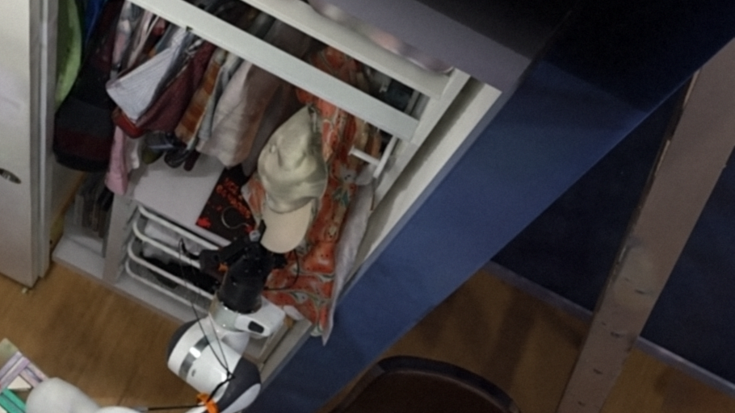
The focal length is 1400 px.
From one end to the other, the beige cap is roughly 0.2 meters.
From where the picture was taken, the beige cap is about 2.3 meters away.
